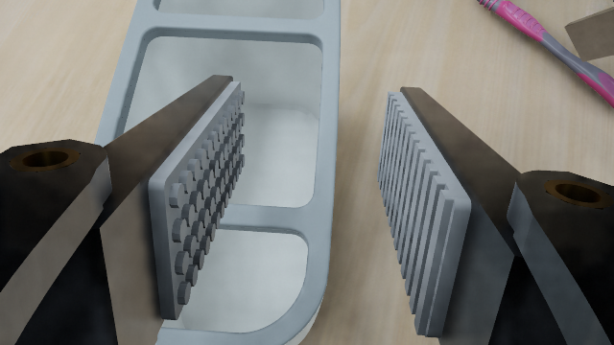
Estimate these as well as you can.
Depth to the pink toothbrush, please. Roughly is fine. about 28 cm
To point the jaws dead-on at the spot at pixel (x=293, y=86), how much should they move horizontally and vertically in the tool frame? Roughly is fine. left 2 cm, down 3 cm
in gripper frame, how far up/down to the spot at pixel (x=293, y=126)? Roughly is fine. down 5 cm
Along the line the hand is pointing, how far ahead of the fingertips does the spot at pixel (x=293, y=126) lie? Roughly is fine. about 16 cm
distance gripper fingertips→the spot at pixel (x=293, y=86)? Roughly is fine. about 16 cm
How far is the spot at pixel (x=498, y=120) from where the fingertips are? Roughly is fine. about 21 cm
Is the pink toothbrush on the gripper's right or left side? right
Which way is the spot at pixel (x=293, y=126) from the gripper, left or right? left
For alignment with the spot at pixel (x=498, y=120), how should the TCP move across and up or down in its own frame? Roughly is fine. right 11 cm, down 5 cm
